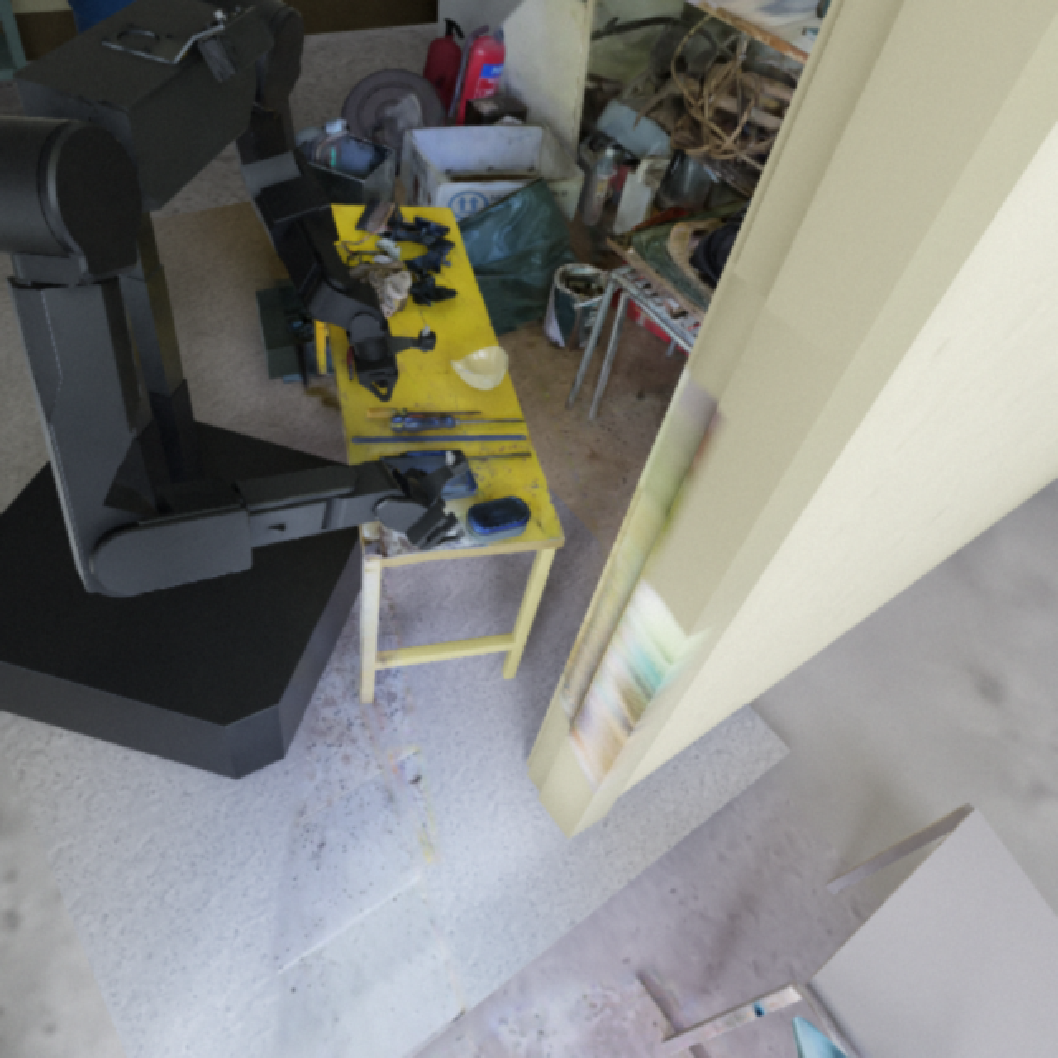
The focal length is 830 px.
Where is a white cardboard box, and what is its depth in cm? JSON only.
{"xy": [501, 169], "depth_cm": 283.1}
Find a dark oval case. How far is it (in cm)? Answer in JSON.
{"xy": [501, 524], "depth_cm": 132.7}
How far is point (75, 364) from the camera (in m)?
0.79
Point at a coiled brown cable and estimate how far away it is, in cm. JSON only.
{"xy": [718, 88], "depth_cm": 247.0}
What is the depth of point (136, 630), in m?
1.39
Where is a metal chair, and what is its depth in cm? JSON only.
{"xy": [614, 334], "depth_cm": 208.1}
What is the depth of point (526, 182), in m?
2.52
